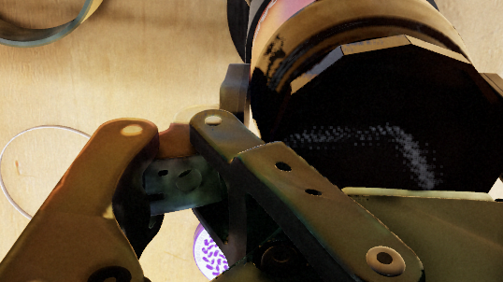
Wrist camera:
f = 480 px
Input: Sideways, where's the rubber band near column 44, row 126 compared to the fingertips? [millimetres] Spell it out.
Output: one hundred sixty-two millimetres left
Input: What depth does the camera see the rubber band near column 44, row 126 at? [millimetres] Spell it out.
Output: two hundred eighty-seven millimetres
Input: In the wrist cam view, is the rubber band near column 44, row 126 up or down from where the gripper points, and by how much? [millimetres] Spell it out.
Output: seventy-one millimetres down
